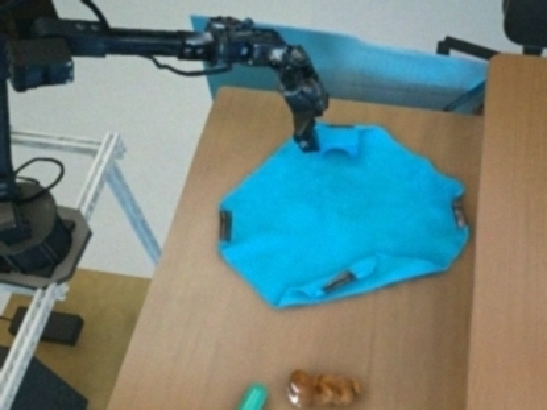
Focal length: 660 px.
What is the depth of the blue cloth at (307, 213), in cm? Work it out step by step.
Real span ≈ 33.5 cm
Edges: (220, 234), (455, 179)
Span in pixels = sqrt((455 - 220)^2 + (234 - 179)^2) = 241 px
Distance from the camera = focal length * real span / span in pixels = 660 * 33.5 / 241 = 91.7 cm
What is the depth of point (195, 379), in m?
0.788
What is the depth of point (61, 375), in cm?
135.5
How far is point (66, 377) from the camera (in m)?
1.352
